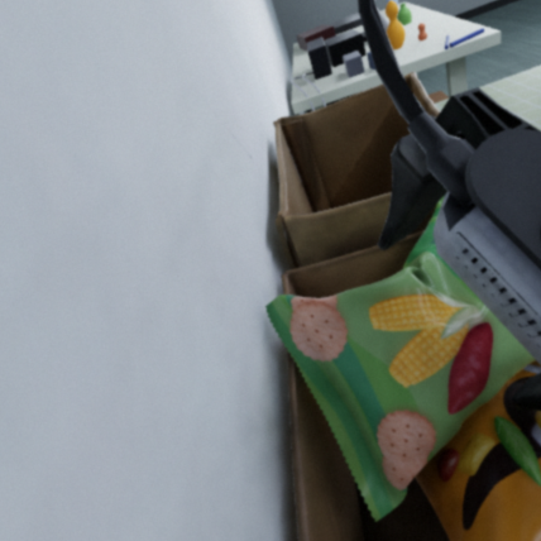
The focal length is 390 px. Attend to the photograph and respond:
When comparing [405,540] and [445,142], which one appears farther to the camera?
[405,540]

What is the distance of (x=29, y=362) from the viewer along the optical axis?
8.1 centimetres

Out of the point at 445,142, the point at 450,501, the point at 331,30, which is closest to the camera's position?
the point at 445,142

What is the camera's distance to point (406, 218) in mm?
195

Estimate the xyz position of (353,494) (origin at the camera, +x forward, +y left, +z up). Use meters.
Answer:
(0.293, -0.064, -0.170)

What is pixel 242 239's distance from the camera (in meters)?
0.261

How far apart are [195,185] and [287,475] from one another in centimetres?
16.3

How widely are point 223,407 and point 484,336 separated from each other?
146 millimetres

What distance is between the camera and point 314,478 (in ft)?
0.681

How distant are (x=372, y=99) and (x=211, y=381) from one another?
0.471m

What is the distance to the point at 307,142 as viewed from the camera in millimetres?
535

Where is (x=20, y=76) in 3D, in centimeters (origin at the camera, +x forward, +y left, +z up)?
(10.3, 6.3, 4.9)

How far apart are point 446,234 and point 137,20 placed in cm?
18.3

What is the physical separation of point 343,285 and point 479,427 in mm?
150

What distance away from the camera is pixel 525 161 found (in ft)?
0.271

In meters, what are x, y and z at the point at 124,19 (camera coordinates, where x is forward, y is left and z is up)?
(0.177, 0.064, 0.112)

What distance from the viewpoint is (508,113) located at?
158 millimetres

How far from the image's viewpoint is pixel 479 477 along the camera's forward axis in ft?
0.599

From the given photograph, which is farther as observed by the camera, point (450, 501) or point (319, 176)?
point (319, 176)

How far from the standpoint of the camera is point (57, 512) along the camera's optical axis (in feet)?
0.253

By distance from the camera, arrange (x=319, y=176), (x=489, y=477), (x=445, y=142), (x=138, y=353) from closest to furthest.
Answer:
(x=445, y=142) → (x=138, y=353) → (x=489, y=477) → (x=319, y=176)

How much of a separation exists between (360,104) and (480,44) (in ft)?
2.708
